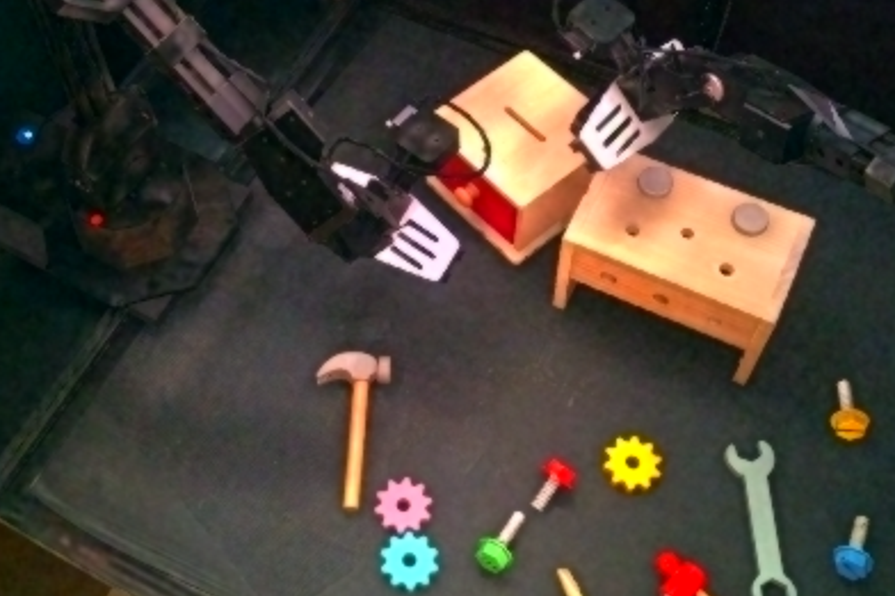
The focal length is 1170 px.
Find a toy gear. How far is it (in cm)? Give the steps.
Location: (644, 469)
Edge pixels: (628, 493), (636, 436)
Apparent size = √((636 - 628)² + (493 - 436)²) = 58 px
Actual size ≈ 5.6 cm
Depth = focal length · actual size / apparent size = 1170 · 5.6 / 58 = 113.0 cm
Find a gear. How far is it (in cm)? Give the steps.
Location: (412, 517)
Edge pixels: (383, 527), (424, 486)
Apparent size = √((424 - 383)² + (527 - 486)²) = 58 px
Actual size ≈ 5.4 cm
Depth = focal length · actual size / apparent size = 1170 · 5.4 / 58 = 108.9 cm
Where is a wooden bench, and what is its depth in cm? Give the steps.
Location: (750, 291)
Edge pixels: (573, 216), (782, 304)
Apparent size = √((782 - 573)² + (304 - 216)²) = 227 px
Actual size ≈ 20.6 cm
Depth = focal length · actual size / apparent size = 1170 · 20.6 / 227 = 106.2 cm
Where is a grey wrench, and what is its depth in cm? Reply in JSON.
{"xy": [754, 478], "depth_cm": 109.3}
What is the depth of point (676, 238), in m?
1.106
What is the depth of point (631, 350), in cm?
118.5
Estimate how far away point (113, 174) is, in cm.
115.0
